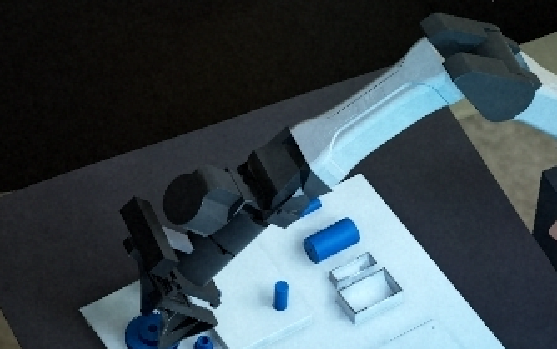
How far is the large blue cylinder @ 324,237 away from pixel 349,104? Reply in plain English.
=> The actual distance between the large blue cylinder @ 324,237 and pixel 349,104 is close to 0.27 meters.
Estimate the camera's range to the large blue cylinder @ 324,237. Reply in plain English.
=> The image puts the large blue cylinder @ 324,237 at a depth of 3.58 meters.
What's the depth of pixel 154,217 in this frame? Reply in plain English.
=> Along the camera's viewing axis, pixel 154,217 is 3.38 meters out.
